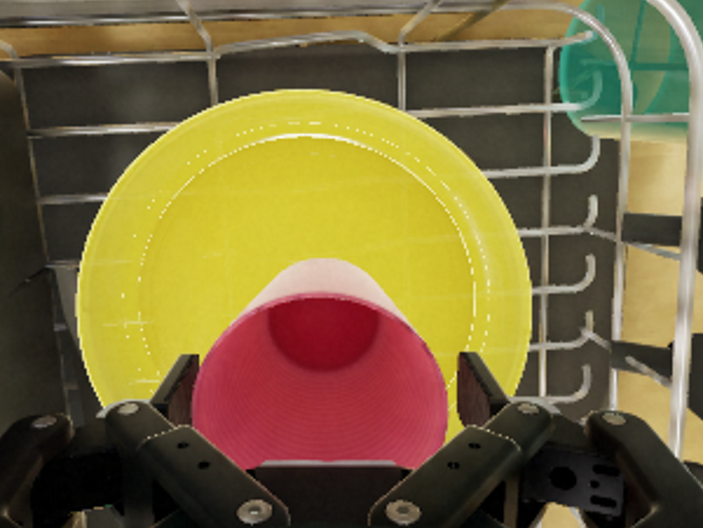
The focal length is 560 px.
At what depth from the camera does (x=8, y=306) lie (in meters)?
0.216

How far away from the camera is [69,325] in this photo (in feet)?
0.871

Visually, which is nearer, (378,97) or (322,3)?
(322,3)

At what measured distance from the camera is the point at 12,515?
0.109 m

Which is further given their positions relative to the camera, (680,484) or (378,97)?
(378,97)

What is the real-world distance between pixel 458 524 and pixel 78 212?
0.257 meters

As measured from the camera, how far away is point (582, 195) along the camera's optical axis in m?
0.323

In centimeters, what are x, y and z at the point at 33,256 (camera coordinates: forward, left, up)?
(24.5, 14.2, 0.4)

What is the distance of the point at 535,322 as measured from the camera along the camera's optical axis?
0.339m

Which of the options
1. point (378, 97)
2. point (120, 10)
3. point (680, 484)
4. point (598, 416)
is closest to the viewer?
point (680, 484)

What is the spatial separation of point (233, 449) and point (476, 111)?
18.6 centimetres

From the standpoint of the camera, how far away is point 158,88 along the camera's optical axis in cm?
27.9

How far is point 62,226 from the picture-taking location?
28.9 centimetres

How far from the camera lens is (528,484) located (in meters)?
0.143

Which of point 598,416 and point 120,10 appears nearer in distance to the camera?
point 598,416

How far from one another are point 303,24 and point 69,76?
0.124m

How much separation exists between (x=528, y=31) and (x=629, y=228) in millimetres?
131

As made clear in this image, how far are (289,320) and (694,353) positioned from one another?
0.176 m

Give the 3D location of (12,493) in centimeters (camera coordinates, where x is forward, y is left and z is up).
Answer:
(11.0, 6.6, -4.4)

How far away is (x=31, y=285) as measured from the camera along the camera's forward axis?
9.48 inches

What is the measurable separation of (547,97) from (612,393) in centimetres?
14.6

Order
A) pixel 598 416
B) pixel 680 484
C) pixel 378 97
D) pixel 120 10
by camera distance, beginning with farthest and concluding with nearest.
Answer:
1. pixel 378 97
2. pixel 120 10
3. pixel 598 416
4. pixel 680 484

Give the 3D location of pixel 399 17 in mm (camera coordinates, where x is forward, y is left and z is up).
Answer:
(298, -26, 135)
